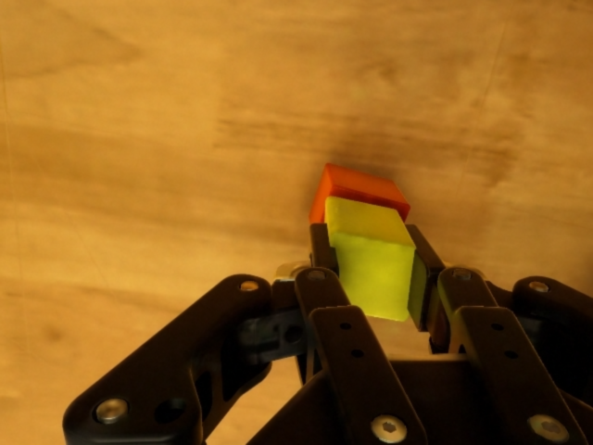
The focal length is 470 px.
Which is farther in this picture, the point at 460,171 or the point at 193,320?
the point at 460,171

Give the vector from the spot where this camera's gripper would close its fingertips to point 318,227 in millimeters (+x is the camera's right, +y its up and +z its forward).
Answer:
(-16, 7, -11)

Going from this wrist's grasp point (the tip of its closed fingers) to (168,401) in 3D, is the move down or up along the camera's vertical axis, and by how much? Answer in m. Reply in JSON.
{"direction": "down", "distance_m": 0.023}

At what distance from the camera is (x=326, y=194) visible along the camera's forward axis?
187 mm

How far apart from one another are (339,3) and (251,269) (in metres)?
0.12

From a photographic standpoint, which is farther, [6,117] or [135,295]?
[135,295]

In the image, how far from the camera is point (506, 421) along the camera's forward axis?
76 mm

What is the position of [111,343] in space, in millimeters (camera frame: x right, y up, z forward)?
(-97, -64, 246)

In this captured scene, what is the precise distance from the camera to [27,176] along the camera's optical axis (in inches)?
8.28

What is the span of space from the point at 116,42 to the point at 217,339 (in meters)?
0.14

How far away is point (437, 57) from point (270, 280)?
12.7cm

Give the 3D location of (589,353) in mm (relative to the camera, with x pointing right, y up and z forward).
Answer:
(74, -33, 118)

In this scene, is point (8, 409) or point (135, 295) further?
point (8, 409)

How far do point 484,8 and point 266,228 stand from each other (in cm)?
13.0

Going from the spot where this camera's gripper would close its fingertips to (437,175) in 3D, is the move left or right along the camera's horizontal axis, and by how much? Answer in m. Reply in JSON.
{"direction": "right", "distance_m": 0.041}

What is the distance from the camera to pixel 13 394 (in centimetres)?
25.8

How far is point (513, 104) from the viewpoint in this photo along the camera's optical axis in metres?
0.20

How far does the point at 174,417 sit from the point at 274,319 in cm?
4.1

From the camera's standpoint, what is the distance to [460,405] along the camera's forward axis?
86mm

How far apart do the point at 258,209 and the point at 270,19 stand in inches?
3.23

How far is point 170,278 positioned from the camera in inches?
9.13

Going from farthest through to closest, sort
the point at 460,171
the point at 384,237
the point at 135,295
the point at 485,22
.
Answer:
the point at 135,295 > the point at 460,171 > the point at 485,22 > the point at 384,237

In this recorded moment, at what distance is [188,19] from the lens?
0.612 ft

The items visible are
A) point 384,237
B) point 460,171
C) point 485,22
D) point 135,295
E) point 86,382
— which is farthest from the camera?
point 86,382

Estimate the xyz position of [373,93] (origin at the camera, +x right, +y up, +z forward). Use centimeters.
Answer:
(3.3, 5.5, 19.9)

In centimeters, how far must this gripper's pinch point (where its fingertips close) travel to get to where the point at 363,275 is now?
2.3

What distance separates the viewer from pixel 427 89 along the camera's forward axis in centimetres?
19.9
